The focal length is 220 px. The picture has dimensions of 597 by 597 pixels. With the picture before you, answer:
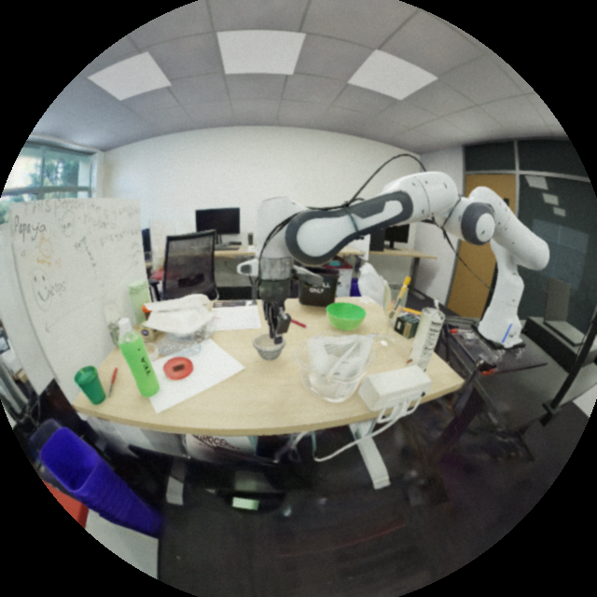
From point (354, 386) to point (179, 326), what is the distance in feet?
1.814

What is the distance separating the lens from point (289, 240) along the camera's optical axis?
366 millimetres

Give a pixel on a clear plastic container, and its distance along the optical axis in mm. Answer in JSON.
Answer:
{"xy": [340, 385], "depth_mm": 436}

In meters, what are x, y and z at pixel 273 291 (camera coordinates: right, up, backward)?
(-0.055, 0.016, -0.482)

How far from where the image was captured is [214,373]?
54.8 centimetres

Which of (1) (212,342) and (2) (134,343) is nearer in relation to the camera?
(2) (134,343)

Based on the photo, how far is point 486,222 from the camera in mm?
325

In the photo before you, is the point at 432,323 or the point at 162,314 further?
the point at 162,314

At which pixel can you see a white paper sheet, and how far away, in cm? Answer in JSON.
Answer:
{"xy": [176, 391], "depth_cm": 46.4}

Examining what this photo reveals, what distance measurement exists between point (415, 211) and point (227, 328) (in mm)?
713

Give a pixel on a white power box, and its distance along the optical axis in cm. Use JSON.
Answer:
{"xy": [382, 384], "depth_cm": 45.4}

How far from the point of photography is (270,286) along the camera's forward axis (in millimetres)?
478

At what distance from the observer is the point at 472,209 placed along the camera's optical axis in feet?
1.111

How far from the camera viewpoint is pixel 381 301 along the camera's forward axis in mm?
1268

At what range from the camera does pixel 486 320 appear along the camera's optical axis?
0.570 meters

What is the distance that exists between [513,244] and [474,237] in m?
0.245

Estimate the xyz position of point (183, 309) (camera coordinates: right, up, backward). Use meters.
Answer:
(-0.410, -0.038, -0.697)

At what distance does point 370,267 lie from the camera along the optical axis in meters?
1.364

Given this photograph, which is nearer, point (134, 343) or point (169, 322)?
point (134, 343)
